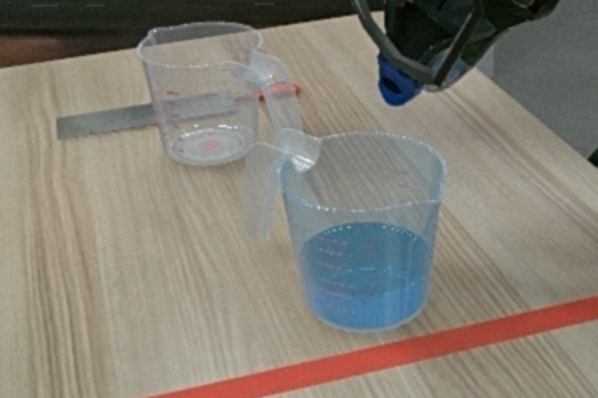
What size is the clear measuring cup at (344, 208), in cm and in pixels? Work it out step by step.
True span ≈ 11.5 cm
Edge pixels: (340, 328), (347, 133)
Span in pixels = √((347 − 340)² + (328 − 133)²) = 195 px
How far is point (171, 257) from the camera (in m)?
0.65
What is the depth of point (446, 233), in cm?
66.2
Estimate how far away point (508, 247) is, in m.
0.64
